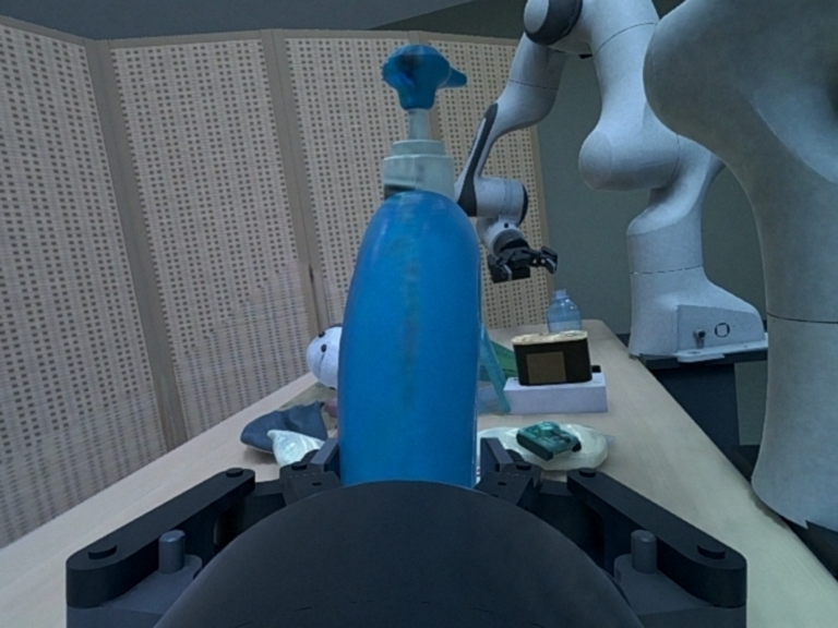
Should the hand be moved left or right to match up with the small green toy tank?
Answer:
right
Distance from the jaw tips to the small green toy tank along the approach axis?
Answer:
10.7 in
